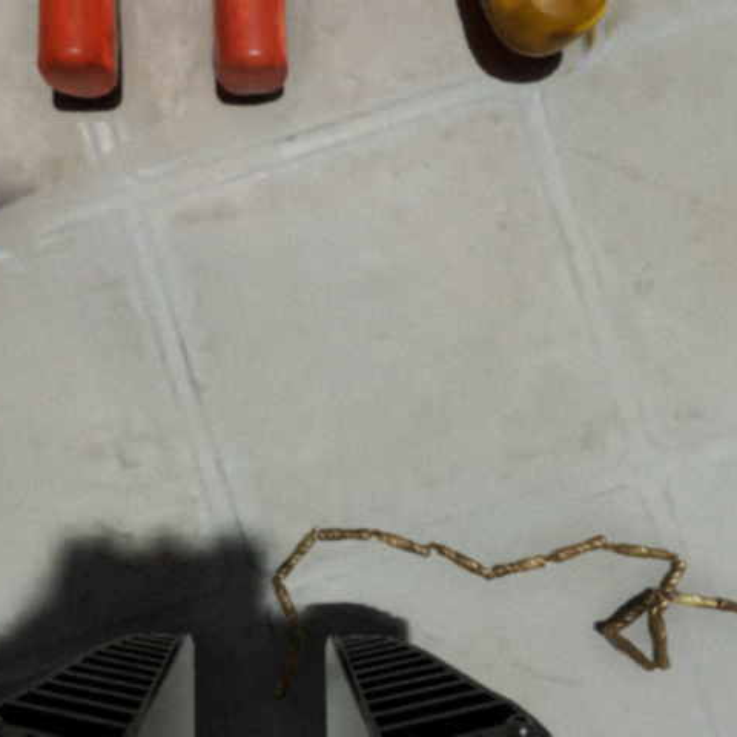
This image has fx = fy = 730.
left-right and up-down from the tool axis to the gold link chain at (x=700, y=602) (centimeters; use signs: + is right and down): [+9.6, -1.0]
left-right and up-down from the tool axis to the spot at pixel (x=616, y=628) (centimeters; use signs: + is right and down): [+7.7, -0.4]
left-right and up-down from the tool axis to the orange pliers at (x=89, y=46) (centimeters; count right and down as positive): [-3.4, -12.4]
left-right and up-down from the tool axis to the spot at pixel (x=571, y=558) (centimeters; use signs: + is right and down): [+6.9, -1.9]
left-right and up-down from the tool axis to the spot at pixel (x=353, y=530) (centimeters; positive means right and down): [+2.0, -2.5]
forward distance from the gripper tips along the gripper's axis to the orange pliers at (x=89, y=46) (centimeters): 0.7
